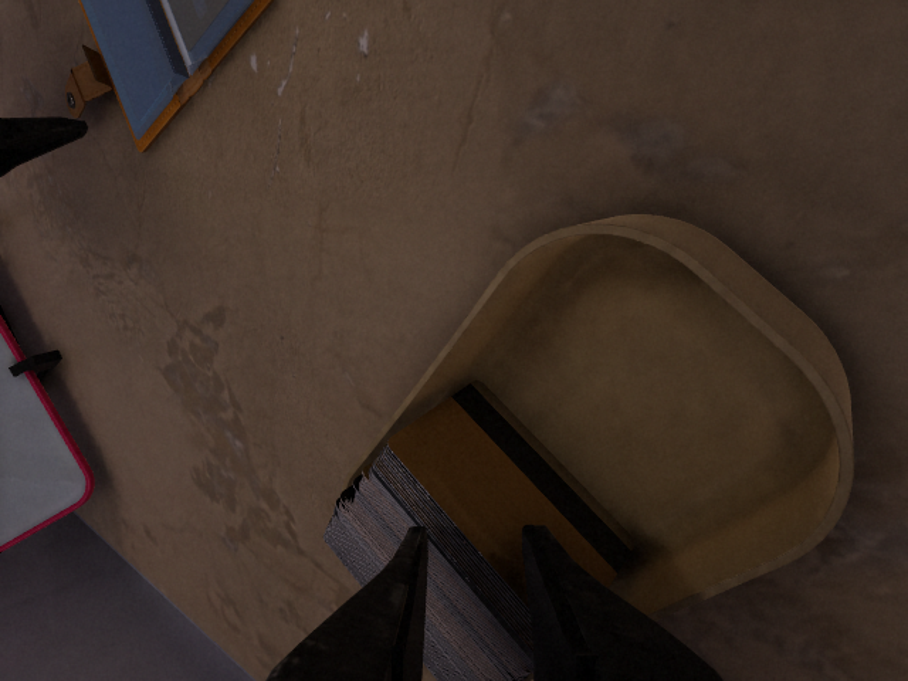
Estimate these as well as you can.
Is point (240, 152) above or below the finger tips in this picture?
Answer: Point (240, 152) appears above the finger tips in the picture.
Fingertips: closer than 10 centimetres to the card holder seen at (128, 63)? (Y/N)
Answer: N
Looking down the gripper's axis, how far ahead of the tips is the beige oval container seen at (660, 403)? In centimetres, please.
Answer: 1.0 centimetres in the pointing direction.
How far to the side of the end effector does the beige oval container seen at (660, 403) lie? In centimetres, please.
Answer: Looks like 6.1 centimetres to the right.
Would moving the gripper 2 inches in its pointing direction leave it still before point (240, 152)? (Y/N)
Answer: Y
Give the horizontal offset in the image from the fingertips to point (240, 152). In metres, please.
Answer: My estimate is 0.117 metres to the left.
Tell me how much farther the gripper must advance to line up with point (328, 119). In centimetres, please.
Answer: 7.0 centimetres more.
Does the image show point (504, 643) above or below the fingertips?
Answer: In the image, point (504, 643) is below the fingertips.
